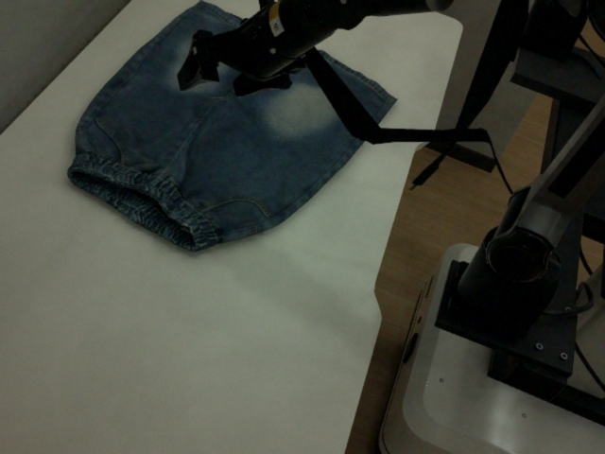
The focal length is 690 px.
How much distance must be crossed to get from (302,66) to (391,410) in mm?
782

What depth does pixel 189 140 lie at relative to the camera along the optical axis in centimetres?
101.9

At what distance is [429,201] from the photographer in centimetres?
215.2

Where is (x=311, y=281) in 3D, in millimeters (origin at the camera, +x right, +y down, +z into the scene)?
(12, 74, 937)

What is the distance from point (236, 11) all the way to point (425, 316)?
70.7 centimetres

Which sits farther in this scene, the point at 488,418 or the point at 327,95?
the point at 488,418

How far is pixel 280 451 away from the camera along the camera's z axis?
77.6cm

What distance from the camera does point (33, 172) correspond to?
0.958 metres

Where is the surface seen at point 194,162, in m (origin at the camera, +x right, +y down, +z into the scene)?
(-0.158, -0.095, 1.003)

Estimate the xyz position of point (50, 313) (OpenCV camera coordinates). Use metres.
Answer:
(-0.303, 0.104, 0.826)

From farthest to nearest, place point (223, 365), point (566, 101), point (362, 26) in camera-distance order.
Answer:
point (362, 26) > point (566, 101) > point (223, 365)

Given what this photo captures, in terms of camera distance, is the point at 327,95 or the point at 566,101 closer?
the point at 327,95

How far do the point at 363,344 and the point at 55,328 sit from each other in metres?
0.381

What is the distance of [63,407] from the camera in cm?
75.7

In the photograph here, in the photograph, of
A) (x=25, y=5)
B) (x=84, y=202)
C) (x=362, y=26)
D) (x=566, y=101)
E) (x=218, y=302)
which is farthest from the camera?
(x=362, y=26)

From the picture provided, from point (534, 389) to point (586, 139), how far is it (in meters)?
0.348

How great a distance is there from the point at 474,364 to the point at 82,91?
85.1 cm

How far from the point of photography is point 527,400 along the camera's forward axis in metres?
1.275

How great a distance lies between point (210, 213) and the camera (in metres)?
0.952

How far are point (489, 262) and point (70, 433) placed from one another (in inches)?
19.09

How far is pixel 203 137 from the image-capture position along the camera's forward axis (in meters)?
1.032

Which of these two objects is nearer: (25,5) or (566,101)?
(25,5)

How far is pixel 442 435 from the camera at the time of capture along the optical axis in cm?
120.8
